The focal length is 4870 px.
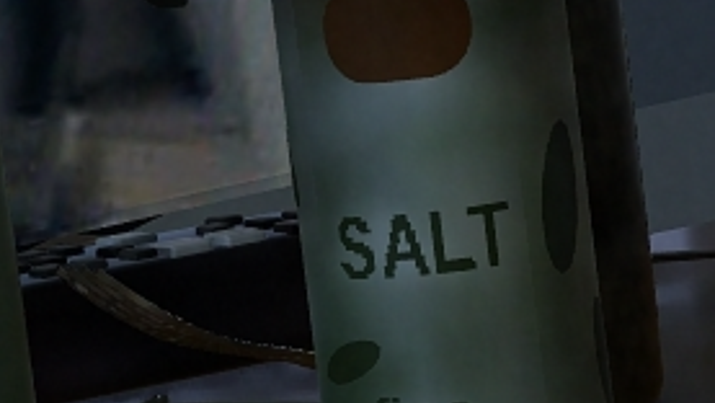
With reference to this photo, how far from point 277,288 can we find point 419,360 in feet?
0.696

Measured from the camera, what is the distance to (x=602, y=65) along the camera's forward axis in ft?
2.423

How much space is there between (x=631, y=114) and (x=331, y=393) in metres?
0.129

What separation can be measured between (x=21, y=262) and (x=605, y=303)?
0.141 m

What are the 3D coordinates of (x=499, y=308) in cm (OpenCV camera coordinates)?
(1.8, 1.4, 62.1)

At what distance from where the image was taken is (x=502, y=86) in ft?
2.031

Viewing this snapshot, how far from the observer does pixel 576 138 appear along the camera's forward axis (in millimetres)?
631

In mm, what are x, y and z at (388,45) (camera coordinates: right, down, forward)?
(4, -20, 616)

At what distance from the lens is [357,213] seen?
0.622 metres

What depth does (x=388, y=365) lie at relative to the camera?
62.4cm

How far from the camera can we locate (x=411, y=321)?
621 mm

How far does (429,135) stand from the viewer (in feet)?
2.026

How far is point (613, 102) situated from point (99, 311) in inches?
4.61

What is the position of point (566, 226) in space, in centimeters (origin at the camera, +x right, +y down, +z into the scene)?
(2.7, 0.3, 62.7)

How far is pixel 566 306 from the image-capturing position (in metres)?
0.627

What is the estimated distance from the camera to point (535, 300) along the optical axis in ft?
2.044
